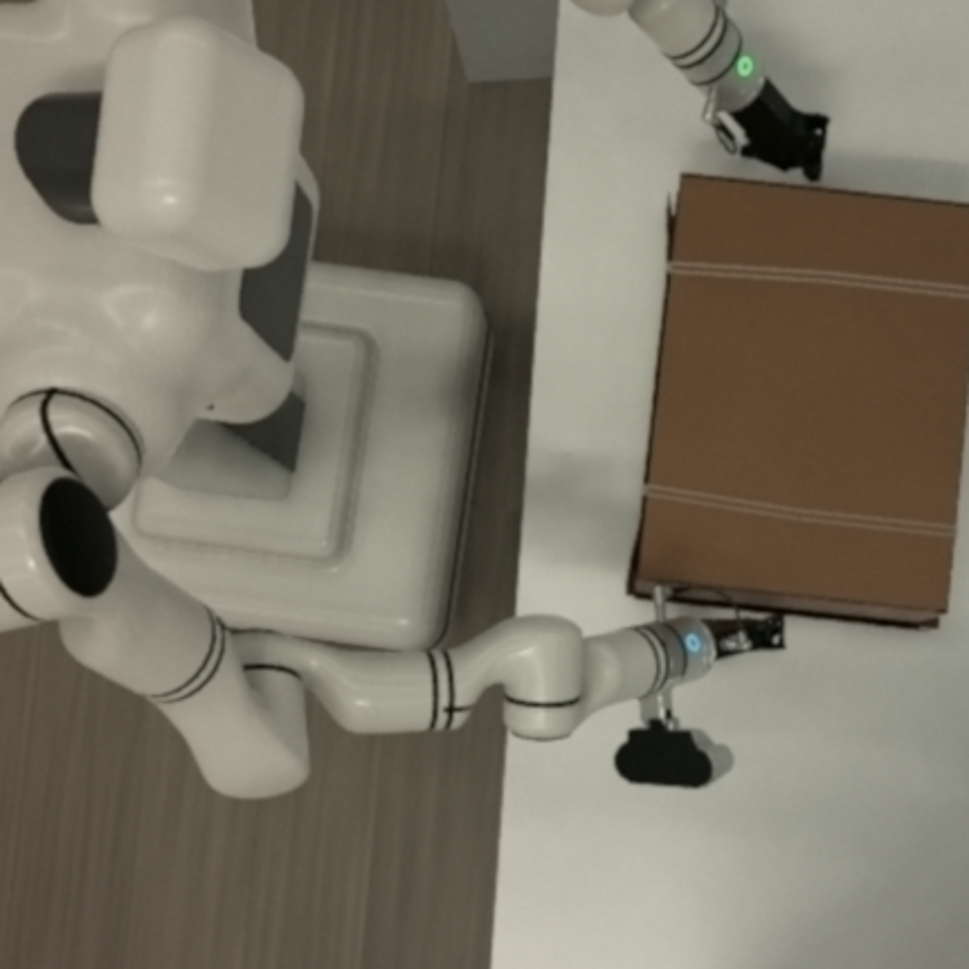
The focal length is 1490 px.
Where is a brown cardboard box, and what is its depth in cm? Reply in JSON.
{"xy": [808, 502], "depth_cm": 134.4}
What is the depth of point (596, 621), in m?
1.487
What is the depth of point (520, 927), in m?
1.470
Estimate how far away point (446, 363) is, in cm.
195.1
